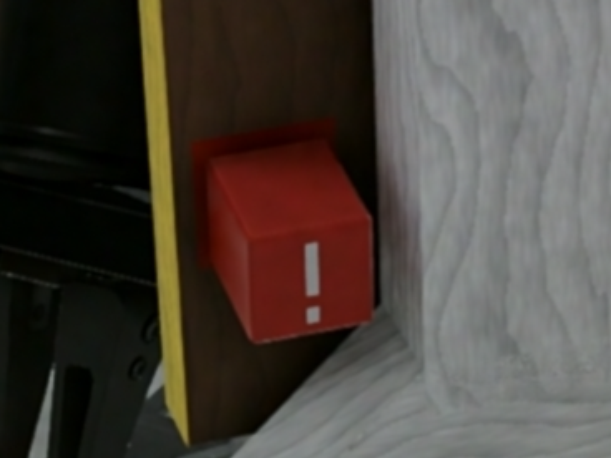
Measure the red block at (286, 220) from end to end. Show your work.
Physical size ≈ 3.4 cm
Edges: (274, 147), (307, 333)
Apparent size = √((307 - 274)² + (333 - 147)²) = 189 px
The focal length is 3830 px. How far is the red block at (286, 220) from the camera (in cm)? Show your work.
Depth = focal length · physical size / apparent size = 3830 · 3.4 / 189 = 68.9 cm
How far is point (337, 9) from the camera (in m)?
0.659
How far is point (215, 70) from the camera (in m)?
0.659
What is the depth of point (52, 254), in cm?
87.7
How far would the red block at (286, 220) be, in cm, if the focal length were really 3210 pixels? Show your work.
Depth = focal length · physical size / apparent size = 3210 · 3.4 / 189 = 57.7 cm
